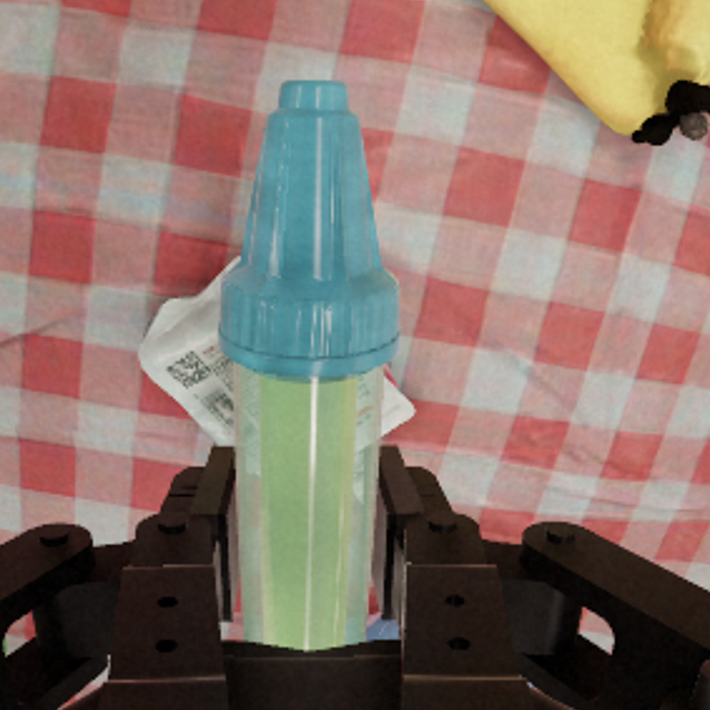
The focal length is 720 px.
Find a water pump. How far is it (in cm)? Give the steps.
Pixel: (314, 420)
Endpoints: (233, 365), (383, 365)
Size in pixels = 383 - 233 = 150 px
Real size ≈ 2.5 cm
Depth = focal length × real size / size in pixels = 720 × 2.5 / 150 = 12.0 cm
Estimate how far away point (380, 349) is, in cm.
11.3
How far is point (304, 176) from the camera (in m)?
0.107
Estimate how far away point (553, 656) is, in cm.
10.3
